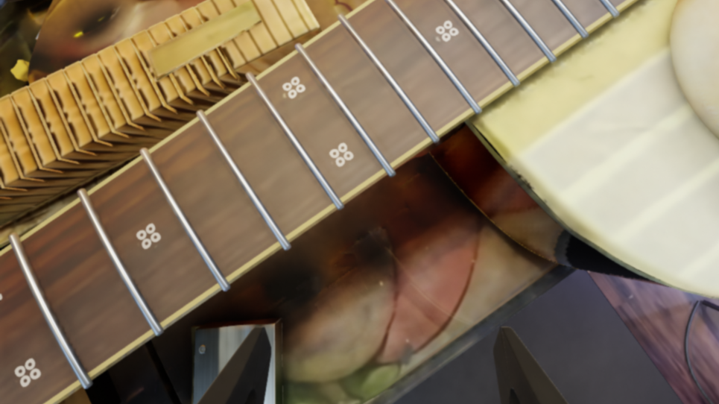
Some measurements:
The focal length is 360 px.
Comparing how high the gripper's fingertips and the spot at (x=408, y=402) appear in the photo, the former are higher.
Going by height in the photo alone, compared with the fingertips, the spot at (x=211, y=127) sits higher.
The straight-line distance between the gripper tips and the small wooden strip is 17.9 centimetres.
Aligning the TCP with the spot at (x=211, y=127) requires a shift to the left.
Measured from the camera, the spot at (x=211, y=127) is 11.8 centimetres away.
